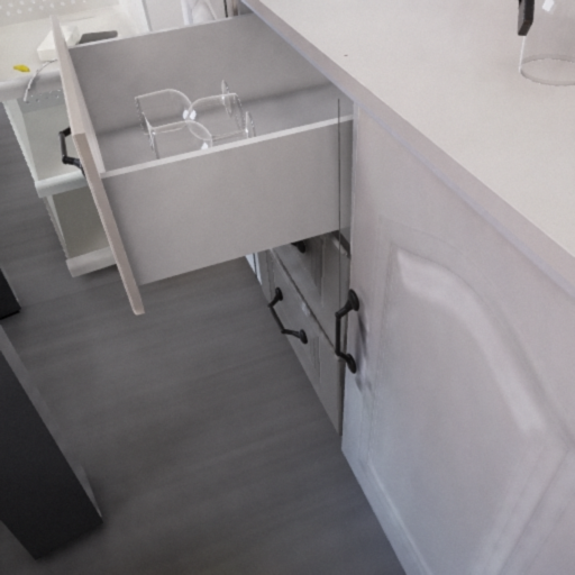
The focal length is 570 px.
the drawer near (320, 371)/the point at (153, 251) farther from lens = the drawer near (320, 371)
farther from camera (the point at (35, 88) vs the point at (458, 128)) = the point at (35, 88)
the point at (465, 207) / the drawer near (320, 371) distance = 54 centimetres
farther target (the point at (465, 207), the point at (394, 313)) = the point at (394, 313)
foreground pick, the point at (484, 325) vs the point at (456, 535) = the point at (484, 325)
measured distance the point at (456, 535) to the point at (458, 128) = 41 centimetres
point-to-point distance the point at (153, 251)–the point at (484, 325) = 32 centimetres
